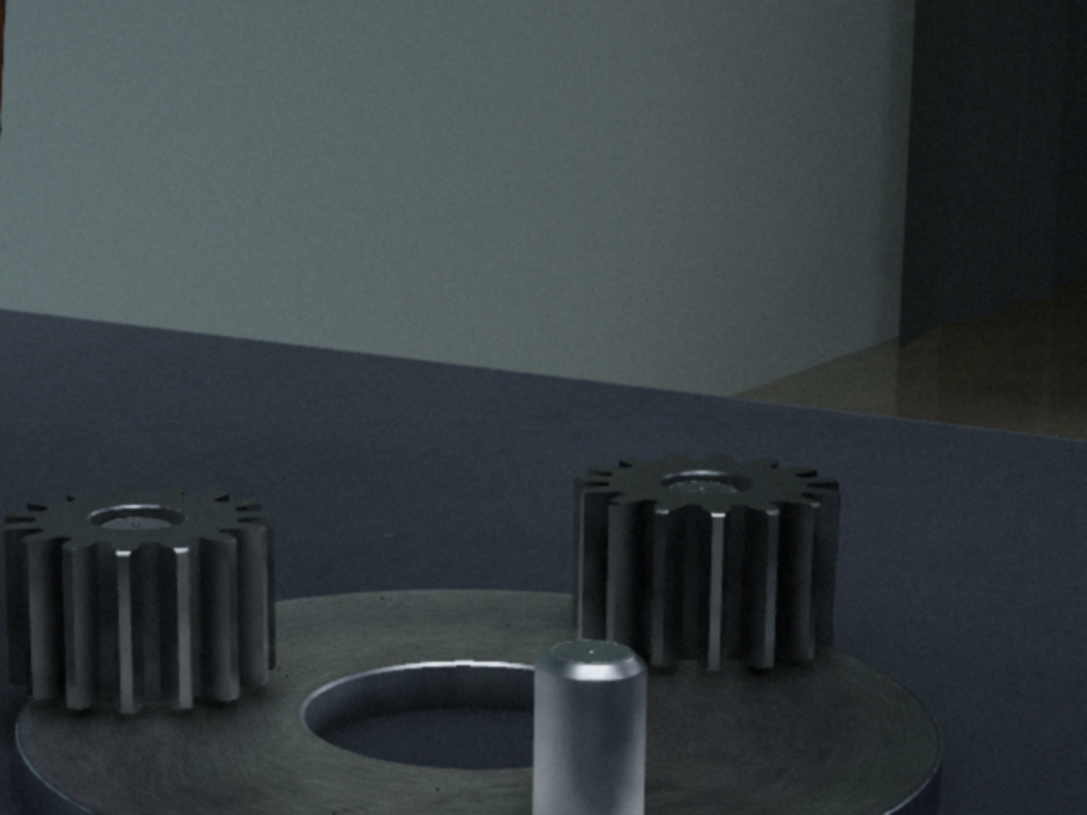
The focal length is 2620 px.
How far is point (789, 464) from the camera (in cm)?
58.6
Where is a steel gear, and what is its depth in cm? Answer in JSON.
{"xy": [674, 586], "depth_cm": 40.9}
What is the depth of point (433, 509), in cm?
55.2
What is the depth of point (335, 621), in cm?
44.4
